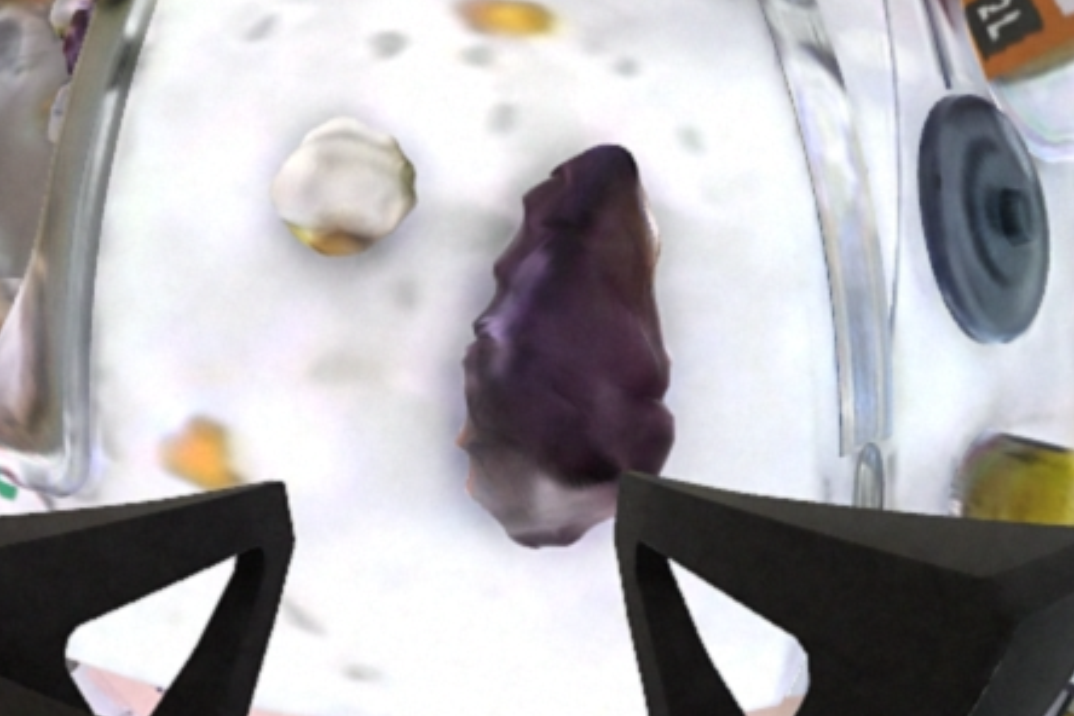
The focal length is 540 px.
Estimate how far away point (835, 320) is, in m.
0.20
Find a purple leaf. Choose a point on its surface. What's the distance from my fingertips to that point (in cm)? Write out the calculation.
Where the fingertips would meet: pixel (448, 512), depth ~ 9.6 cm
Purple leaf: pixel (543, 330), depth ~ 14.7 cm
Ahead = object depth - fingertip depth = 14.7 - 9.6 = 5.1 cm
Right of the fingertips ~ 2.2 cm
Down from the fingertips ~ -3.8 cm
Straight-line distance = sqrt(ahead**2 + right**2 + down**2) = sqrt(5.1**2 + 2.2**2 + (-3.8)**2) = 6.7 cm
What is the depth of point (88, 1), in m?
0.26
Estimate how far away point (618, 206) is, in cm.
15.3
